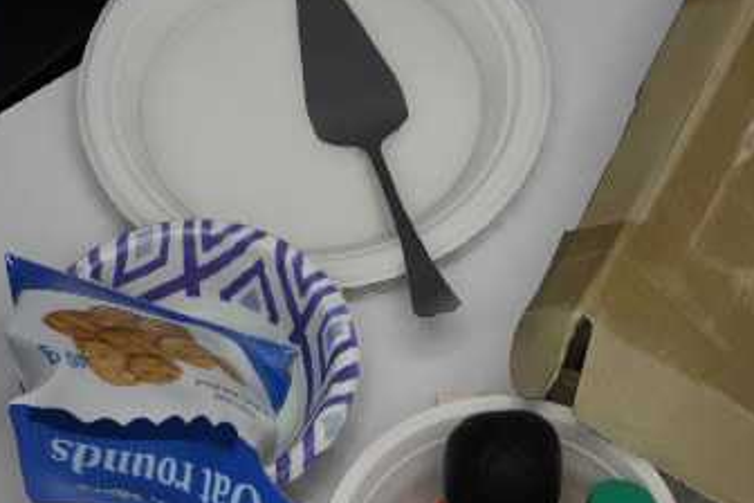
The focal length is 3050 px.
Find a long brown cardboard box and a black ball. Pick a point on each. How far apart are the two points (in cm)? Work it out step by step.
Long brown cardboard box: pixel (737, 304), depth: about 133.2 cm
Black ball: pixel (499, 492), depth: about 128.1 cm
Gap in the image plane: about 13.6 cm
Depth gap = 133.2 - 128.1 = 5.1 cm
Straight-line distance = sqrt(gap in the image plane^2 + depth gap^2) = sqrt(13.6^2 + 5.1^2) = 14.5 cm
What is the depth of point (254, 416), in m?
1.318
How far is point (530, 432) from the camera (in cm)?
128.6
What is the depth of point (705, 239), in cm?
133.7
